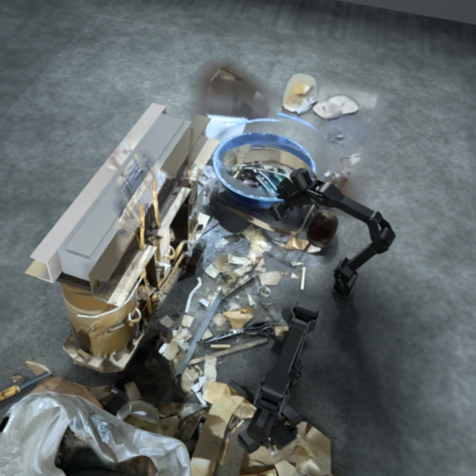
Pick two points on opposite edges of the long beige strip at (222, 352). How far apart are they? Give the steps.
Actual size ≈ 29.1 cm
Edge pixels: (189, 363), (267, 339)
Apparent size = √((267 − 189)² + (363 − 339)²) = 82 px
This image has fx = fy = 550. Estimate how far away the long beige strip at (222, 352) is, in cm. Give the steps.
Depth = focal length × actual size / apparent size = 550 × 29.1 / 82 = 195.2 cm
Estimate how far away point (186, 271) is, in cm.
215.7
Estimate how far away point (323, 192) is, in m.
1.85
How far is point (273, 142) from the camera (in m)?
2.63
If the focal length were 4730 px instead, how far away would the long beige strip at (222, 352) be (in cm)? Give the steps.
Depth = focal length × actual size / apparent size = 4730 × 29.1 / 82 = 1678.6 cm
